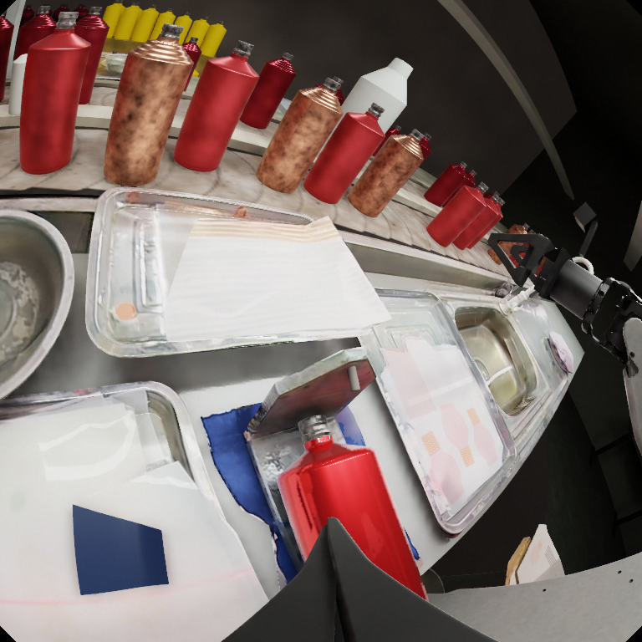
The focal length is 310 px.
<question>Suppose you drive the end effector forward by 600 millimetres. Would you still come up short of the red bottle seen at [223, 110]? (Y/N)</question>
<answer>N</answer>
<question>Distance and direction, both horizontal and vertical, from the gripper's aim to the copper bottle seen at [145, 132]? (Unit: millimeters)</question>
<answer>left 199 millimetres, up 271 millimetres</answer>
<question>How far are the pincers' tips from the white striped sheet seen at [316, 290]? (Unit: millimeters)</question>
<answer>265 millimetres</answer>
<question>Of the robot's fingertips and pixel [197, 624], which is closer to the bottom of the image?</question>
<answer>pixel [197, 624]</answer>
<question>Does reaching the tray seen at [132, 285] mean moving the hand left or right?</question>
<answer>left</answer>
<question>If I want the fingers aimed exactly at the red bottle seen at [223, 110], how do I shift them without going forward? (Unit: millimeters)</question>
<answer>left 133 millimetres, up 336 millimetres</answer>
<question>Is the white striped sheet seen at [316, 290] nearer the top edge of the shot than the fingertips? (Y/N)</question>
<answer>Y</answer>
